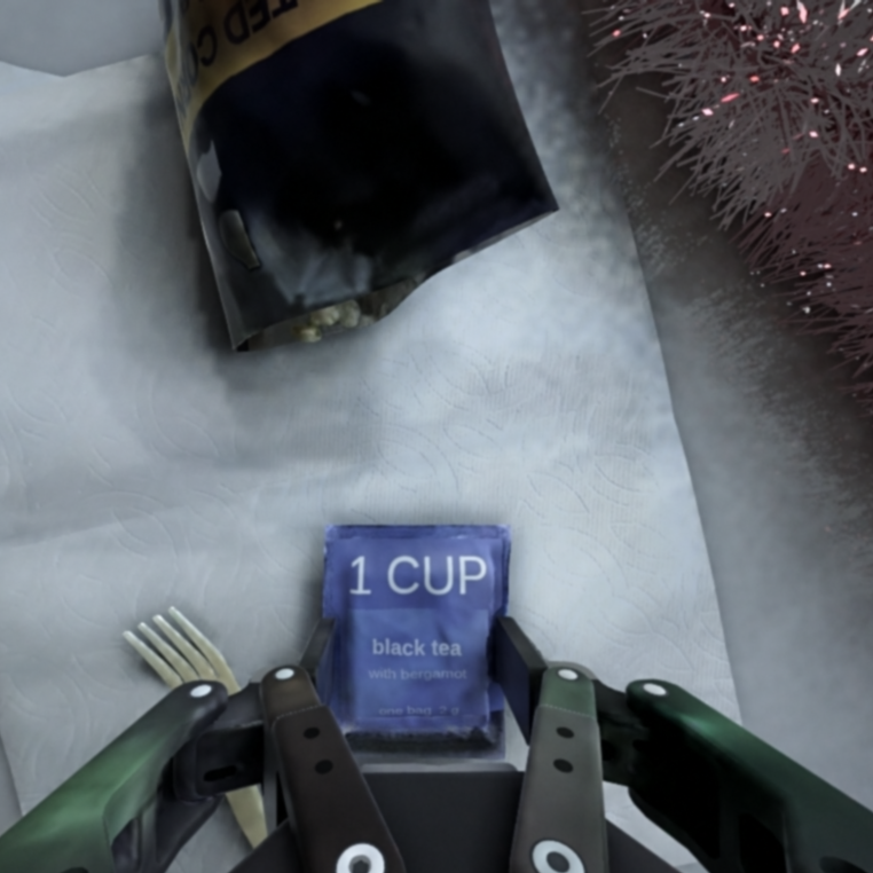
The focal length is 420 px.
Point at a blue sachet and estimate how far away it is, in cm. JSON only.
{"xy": [395, 661], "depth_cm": 14.2}
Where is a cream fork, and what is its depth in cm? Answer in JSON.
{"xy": [199, 662], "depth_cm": 15.8}
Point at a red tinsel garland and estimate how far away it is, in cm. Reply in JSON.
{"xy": [817, 102], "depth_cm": 13.6}
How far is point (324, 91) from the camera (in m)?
0.101
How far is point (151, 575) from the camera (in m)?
0.161
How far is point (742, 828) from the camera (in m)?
0.076
